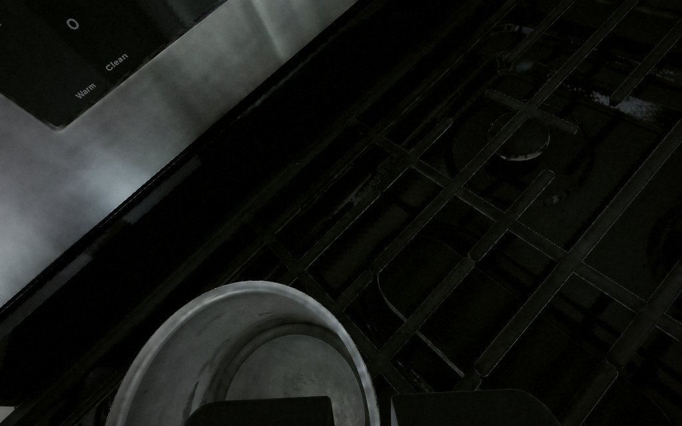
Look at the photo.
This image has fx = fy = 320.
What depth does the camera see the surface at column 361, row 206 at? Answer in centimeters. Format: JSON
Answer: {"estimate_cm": 29.1}
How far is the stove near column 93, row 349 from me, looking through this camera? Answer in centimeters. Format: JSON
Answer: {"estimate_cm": 29.9}
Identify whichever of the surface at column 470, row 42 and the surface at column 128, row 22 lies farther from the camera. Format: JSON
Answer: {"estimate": "surface at column 470, row 42"}
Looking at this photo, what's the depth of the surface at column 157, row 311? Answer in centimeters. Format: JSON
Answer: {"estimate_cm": 33.6}
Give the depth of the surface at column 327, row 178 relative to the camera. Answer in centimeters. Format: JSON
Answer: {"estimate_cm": 31.6}
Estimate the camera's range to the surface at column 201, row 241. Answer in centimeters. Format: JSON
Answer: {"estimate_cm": 32.3}
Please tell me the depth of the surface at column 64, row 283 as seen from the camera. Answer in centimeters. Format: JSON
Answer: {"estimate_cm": 28.1}
